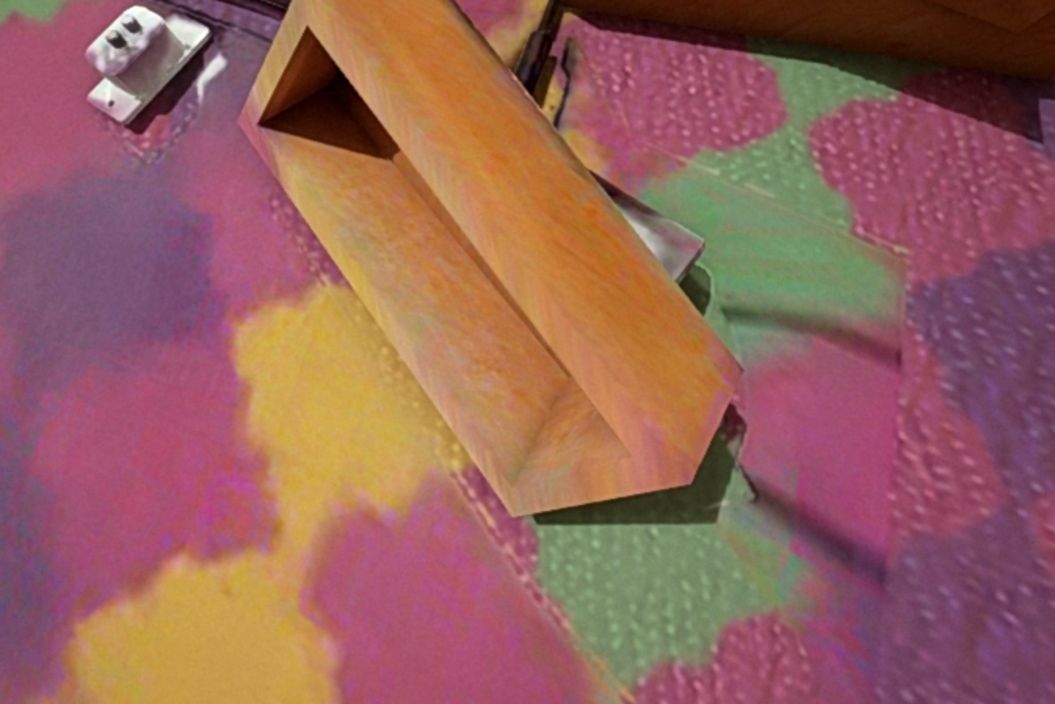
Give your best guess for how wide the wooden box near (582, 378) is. Approximately 0.088 metres
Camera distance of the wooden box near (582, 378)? Approximately 0.123 metres
